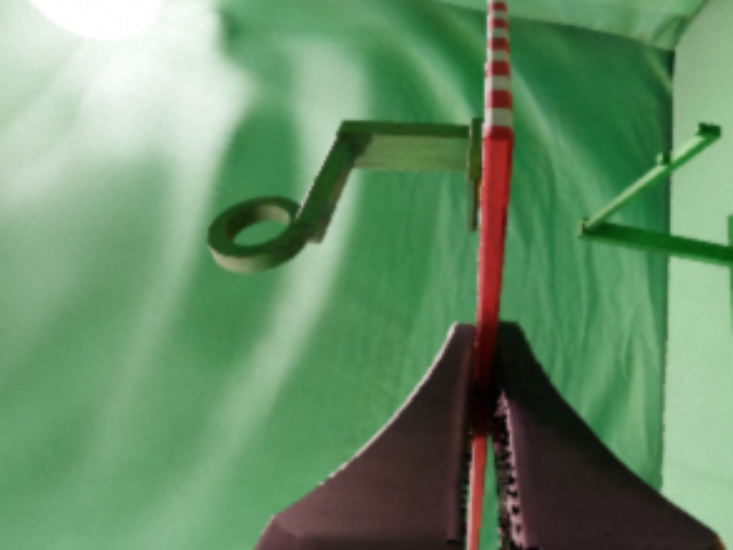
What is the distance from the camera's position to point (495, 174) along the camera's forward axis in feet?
0.20

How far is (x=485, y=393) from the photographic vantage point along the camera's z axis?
10.4cm

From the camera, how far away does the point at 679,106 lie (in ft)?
1.71

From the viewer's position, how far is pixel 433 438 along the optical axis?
84 mm

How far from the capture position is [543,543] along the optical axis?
0.187ft

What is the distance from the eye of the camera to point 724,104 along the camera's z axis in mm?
424

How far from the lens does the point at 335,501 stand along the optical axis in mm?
71
